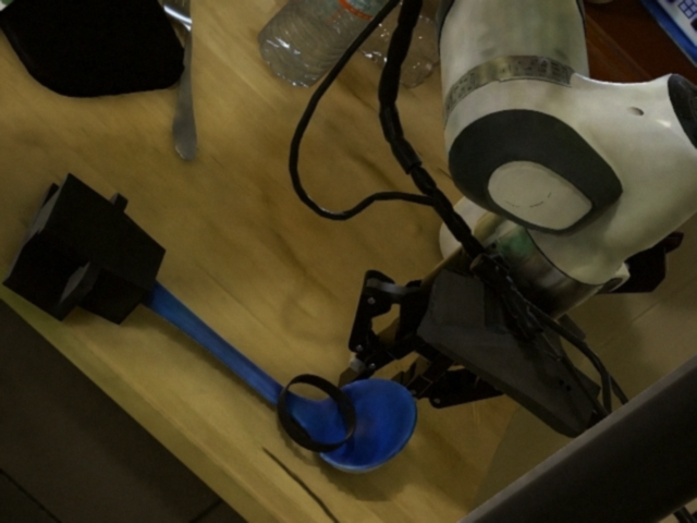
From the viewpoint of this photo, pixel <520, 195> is 1.22 metres away.
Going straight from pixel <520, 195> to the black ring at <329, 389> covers 0.26 metres.
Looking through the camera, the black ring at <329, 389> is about 1.41 metres away.
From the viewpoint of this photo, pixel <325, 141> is 1.61 metres away.
